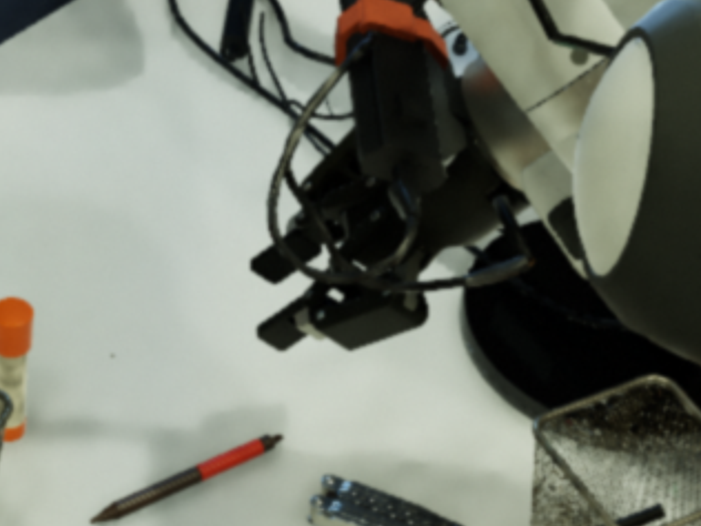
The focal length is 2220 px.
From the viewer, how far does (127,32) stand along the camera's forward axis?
1640 millimetres

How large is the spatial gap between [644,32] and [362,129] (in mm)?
452

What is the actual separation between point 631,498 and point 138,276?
351 millimetres

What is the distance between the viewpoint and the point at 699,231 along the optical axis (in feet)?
1.93

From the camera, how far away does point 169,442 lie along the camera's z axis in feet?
4.41

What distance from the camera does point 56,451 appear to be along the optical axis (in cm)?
132.9

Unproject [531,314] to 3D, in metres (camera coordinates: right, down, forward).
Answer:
(0.116, 0.033, 1.441)

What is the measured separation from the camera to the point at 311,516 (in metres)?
1.30

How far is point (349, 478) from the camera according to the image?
1.34 metres

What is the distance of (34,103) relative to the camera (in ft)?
5.14

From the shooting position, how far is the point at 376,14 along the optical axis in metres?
1.11

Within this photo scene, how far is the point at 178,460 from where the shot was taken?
1.33 metres

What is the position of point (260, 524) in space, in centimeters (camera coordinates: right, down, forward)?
(-5.3, 15.3, 130.6)

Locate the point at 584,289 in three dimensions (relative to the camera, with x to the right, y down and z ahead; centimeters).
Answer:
(15.2, 1.7, 146.3)

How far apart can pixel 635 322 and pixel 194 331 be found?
81.2 centimetres
